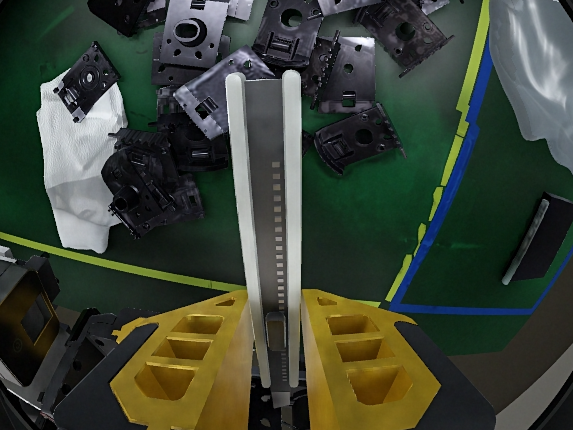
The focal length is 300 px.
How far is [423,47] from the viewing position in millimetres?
158

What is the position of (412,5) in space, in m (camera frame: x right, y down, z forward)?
(0.077, -0.129, 0.140)

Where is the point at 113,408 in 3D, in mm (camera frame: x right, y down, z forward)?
(-28, 31, 35)

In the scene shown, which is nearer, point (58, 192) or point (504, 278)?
point (58, 192)

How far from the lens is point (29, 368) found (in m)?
0.080

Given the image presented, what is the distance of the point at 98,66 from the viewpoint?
16.7 cm

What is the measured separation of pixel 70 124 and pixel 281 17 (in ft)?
0.583

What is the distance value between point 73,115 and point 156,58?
8.3 cm

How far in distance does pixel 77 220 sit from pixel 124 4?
175 millimetres

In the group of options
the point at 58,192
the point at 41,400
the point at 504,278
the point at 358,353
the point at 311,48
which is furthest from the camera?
the point at 504,278

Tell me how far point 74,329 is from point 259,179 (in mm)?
161

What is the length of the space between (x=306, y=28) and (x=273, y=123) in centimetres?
13.0

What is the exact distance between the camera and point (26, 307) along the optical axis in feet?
0.277

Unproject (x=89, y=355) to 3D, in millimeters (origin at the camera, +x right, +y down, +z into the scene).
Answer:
(-109, 77, 126)

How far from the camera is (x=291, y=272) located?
0.079 m

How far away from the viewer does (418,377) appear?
44mm

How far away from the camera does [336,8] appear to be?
13.0cm

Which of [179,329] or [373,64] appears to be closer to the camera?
[179,329]

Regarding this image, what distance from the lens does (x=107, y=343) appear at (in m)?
0.130

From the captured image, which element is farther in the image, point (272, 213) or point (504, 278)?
point (504, 278)

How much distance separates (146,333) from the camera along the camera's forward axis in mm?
61

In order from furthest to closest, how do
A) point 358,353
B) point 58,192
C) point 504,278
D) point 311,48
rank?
point 504,278 → point 58,192 → point 311,48 → point 358,353

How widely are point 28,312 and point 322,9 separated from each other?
0.684 ft
